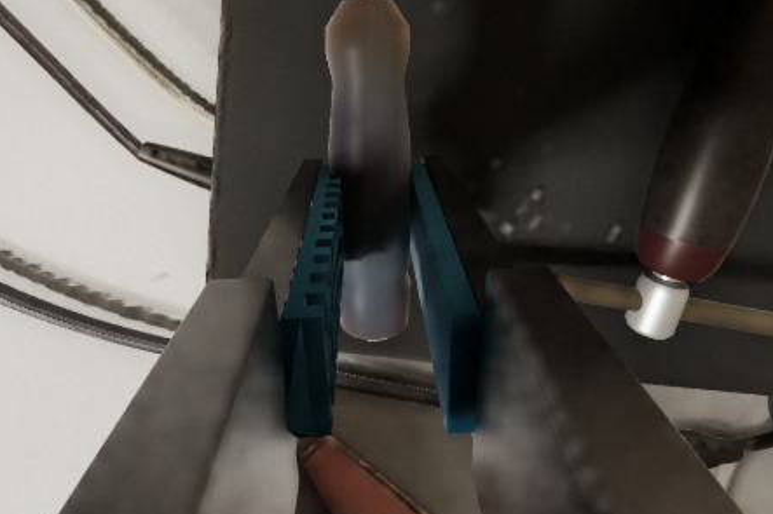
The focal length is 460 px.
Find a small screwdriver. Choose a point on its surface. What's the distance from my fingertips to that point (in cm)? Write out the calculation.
Where the fingertips would meet: at (373, 199), depth ≈ 9.1 cm
Small screwdriver: at (381, 298), depth ≈ 8.6 cm
Ahead = object depth - fingertip depth = 8.6 - 9.1 = -0.5 cm
Right of the fingertips ≈ 0.2 cm
Down from the fingertips ≈ 1.9 cm
Total distance = √(ahead² + right² + down²) = √((-0.5)² + 0.2² + 1.9²) = 2.0 cm
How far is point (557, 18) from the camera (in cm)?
10.8
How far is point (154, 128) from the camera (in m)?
0.163
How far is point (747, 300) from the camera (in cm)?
13.6
